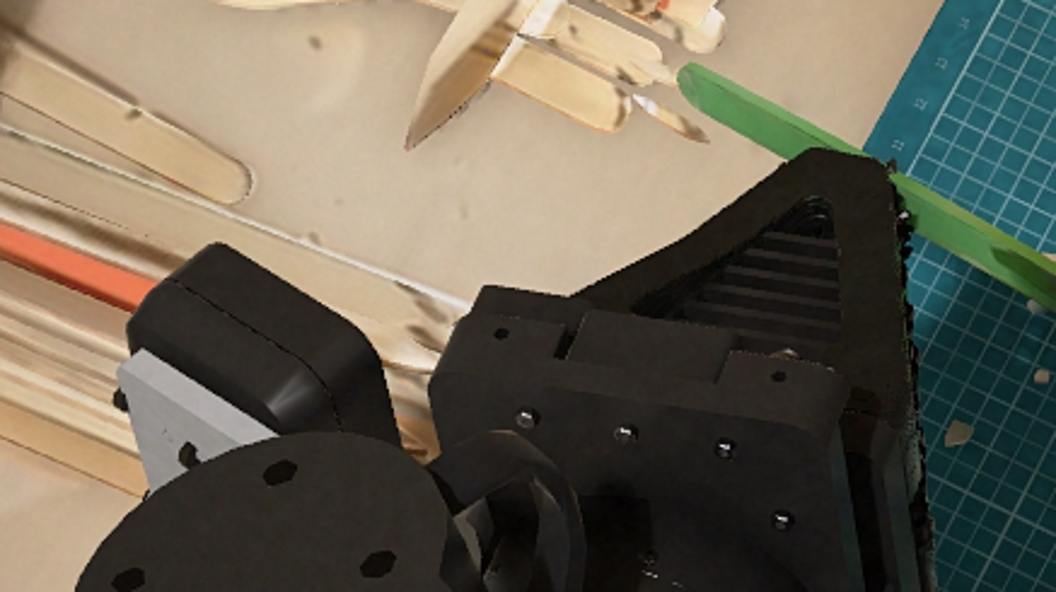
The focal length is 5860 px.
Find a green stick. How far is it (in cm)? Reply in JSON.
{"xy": [1023, 262], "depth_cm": 96.2}
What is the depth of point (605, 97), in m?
1.162
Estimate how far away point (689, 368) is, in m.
0.891
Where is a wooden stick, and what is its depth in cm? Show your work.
Position in the image: (479, 44)
Endpoints: (437, 44), (489, 77)
Span in pixels = sqrt((489 - 437)**2 + (77 - 44)**2) = 62 px
Actual span ~ 1.2 cm
Depth = focal length * actual span / span in pixels = 5860 * 1.2 / 62 = 113.4 cm
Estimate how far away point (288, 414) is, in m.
0.925
